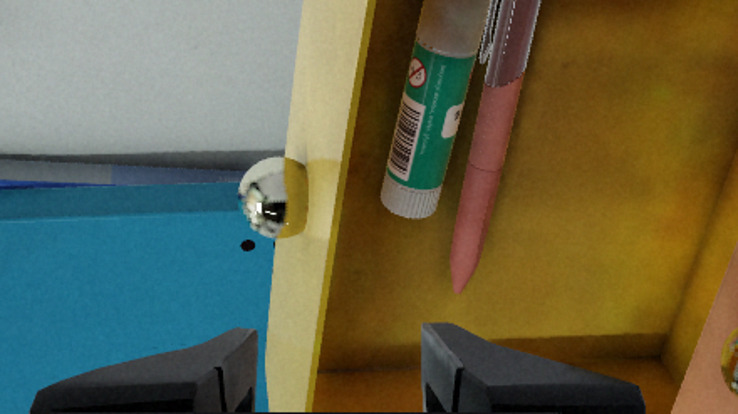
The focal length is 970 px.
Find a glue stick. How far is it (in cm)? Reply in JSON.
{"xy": [411, 195], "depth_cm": 31.4}
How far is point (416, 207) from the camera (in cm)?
31.5
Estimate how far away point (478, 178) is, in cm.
32.5
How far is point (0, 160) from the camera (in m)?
0.409
